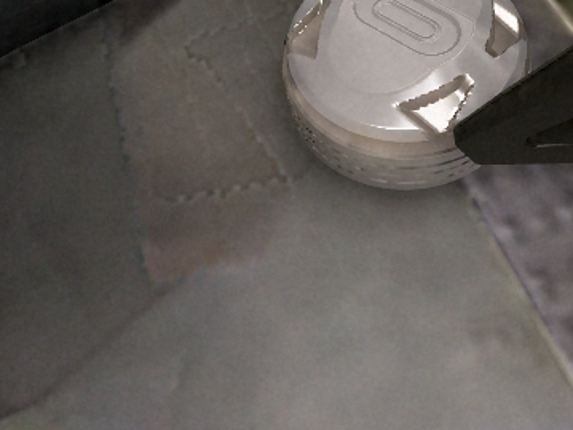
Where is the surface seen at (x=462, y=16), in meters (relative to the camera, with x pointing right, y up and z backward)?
(0.054, 0.061, -0.176)

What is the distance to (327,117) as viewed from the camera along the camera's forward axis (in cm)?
18.0

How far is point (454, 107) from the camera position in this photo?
17.3cm

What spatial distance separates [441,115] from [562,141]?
4.9cm

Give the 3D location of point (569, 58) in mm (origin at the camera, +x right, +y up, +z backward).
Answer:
(54, 30, -108)

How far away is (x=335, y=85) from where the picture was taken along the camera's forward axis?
7.01 inches

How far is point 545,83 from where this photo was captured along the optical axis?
0.368 feet

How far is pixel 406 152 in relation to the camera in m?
0.177

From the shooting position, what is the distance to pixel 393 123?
0.564 feet

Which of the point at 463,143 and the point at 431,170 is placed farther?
the point at 431,170

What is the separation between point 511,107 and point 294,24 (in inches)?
3.74

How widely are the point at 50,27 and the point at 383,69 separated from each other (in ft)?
0.516

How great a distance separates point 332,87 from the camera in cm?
17.8

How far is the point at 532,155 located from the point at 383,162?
0.054 meters

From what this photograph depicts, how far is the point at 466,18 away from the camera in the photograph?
0.577 ft

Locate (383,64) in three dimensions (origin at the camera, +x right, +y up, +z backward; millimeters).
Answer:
(29, 45, -175)

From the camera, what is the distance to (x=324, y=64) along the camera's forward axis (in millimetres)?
181

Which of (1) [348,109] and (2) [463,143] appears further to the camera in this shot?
(1) [348,109]

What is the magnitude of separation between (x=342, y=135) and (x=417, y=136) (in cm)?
2.3

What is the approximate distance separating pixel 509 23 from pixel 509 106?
0.256 feet
